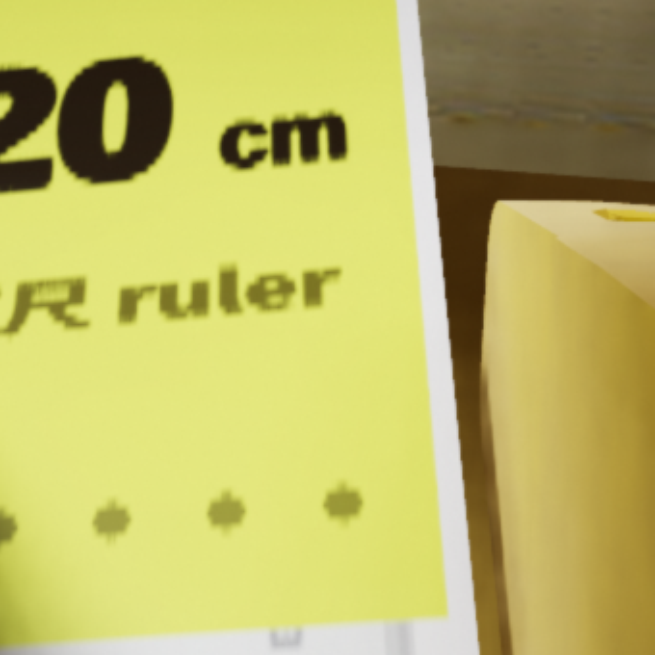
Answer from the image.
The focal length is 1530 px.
Prompt: Which has the larger depth value, the surface at <338, 567> or the surface at <101, 18>?
Response: The surface at <101, 18>.

Prompt: what depth is the surface at <228, 353> at
Roughly is fine.
Response: Approx. 3 inches.

Prompt: The surface at <116, 501> is how far from the camera? Roughly is fine.
Response: Approx. 3 inches.

Prompt: The surface at <278, 621> — depth? Roughly is fine.
Response: Approx. 3 inches.

Prompt: Looking at this photo, what's the depth of the surface at <220, 642>? Roughly is fine.
Response: Approx. 3 inches.

